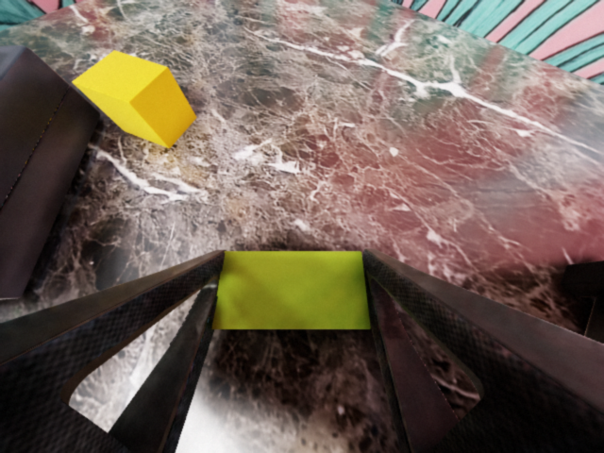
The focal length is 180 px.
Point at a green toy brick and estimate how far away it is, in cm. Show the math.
Position in the image: (333, 296)
Edge pixels: (218, 290), (365, 290)
Apparent size = 365 - 218 = 147 px
Actual size ≈ 6.2 cm
Depth = focal length × actual size / apparent size = 180 × 6.2 / 147 = 7.6 cm
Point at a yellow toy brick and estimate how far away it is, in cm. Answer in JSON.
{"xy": [149, 96], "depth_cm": 10.0}
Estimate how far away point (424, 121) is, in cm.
13.2
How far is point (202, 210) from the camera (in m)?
0.106
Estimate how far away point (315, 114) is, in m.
0.134
